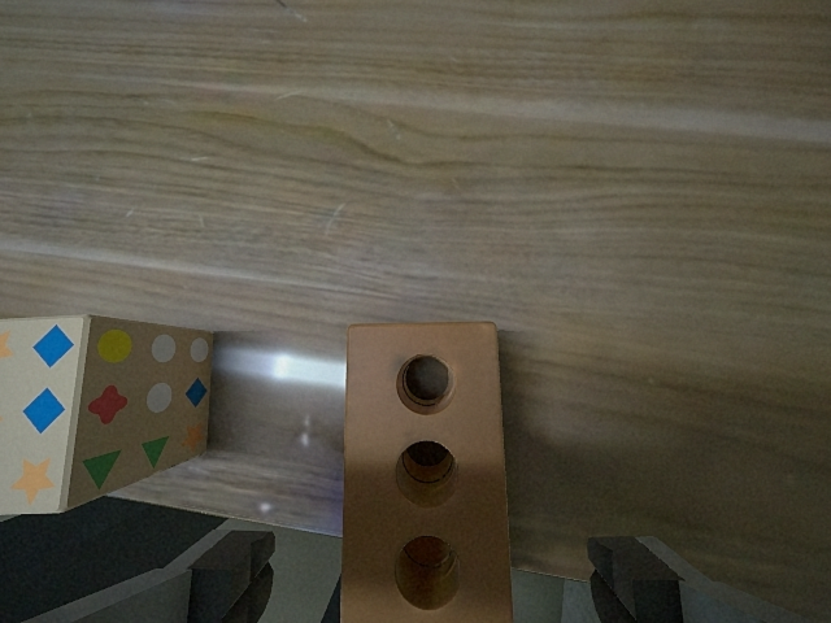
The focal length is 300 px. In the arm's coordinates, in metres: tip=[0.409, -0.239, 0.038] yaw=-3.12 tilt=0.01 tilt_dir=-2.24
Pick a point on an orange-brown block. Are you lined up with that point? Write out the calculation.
Orange-brown block: pixel (464, 579)
Going straight down, the gripper lands at: (427, 519)
Error right in the image: about 0.011 m
Error up in the image: about -0.016 m
Image right, in the arm's axes = (cos(yaw), sin(yaw)) = (cos(-3.12), sin(-3.12)) = (-1.000, -0.022)
Image up, in the arm's axes = (-sin(yaw), cos(yaw)) = (0.022, -1.000)
Move = error right * image right + error up * image up = 0.011 * (-1.000, -0.022) + (-0.016) * (0.022, -1.000) = (-0.011, 0.016) m
Target = tip + move = (0.409, -0.239) + (-0.011, 0.016) = (0.398, -0.223) m
Length of the move = sqrt((-0.011)^2 + 0.016^2) = 0.019 m
Lined up (within 0.02 m)? 0.019 < 0.02, so yes
